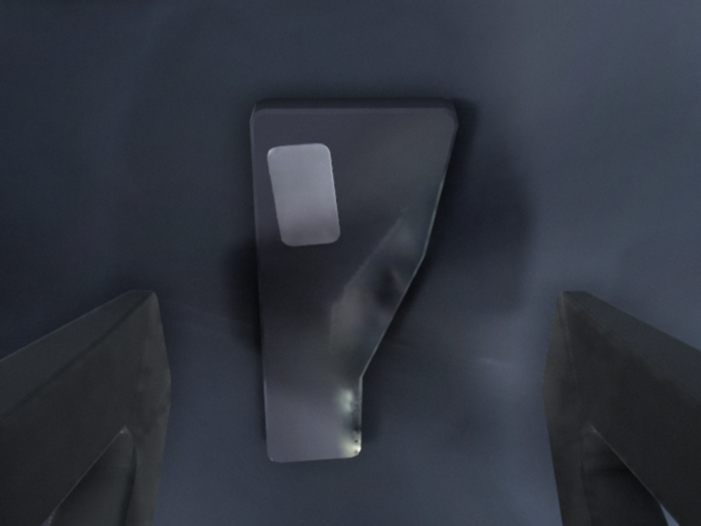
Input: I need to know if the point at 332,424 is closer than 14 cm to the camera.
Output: Yes
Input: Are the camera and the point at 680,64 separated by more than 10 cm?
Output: No
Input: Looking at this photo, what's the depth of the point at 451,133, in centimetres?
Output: About 7.8 cm from the camera.
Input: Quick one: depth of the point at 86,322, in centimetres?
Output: That's 6.7 cm.
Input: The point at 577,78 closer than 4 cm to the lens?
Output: No
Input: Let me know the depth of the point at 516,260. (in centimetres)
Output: Roughly 9.0 cm from the viewpoint.
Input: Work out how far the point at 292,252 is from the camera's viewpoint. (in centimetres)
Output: 8.5 cm, roughly.
